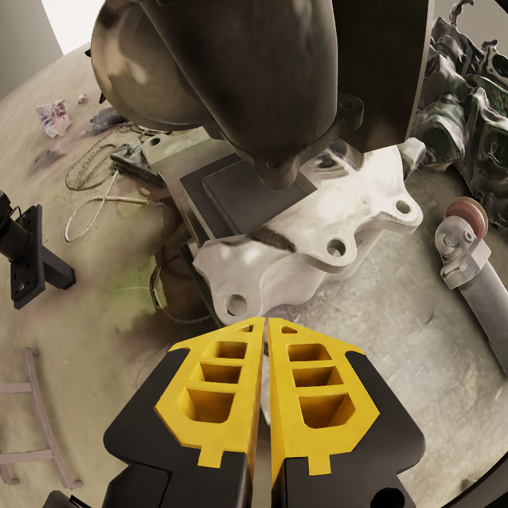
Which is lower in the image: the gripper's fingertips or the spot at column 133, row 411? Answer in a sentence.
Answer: The spot at column 133, row 411 is lower in the image.
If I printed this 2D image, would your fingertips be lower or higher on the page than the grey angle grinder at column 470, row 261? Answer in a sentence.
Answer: In the 2D image, the fingertips appear lower than the grey angle grinder at column 470, row 261.
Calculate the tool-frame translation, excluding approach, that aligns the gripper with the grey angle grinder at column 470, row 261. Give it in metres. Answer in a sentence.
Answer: Shift 0.253m right and 0.048m down.
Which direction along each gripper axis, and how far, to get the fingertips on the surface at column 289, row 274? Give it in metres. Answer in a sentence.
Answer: It's 0.019m right, 0.041m down and 0.095m forward in the gripper's frame.
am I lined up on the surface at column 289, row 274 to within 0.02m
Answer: no
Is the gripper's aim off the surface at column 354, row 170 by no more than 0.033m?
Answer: no
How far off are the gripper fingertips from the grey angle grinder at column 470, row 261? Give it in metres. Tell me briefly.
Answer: Something like 0.289m.
